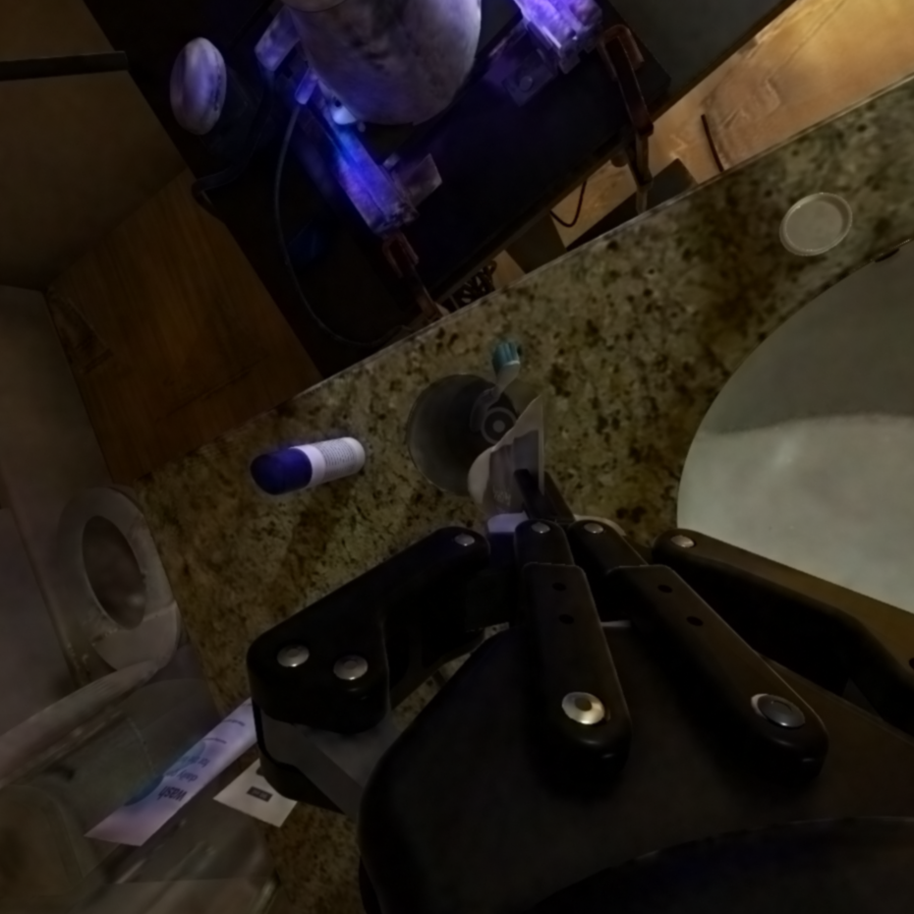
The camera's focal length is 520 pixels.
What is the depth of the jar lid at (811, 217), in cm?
32.8
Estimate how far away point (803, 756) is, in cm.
6.3
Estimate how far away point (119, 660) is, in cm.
140.8
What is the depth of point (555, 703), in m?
0.07
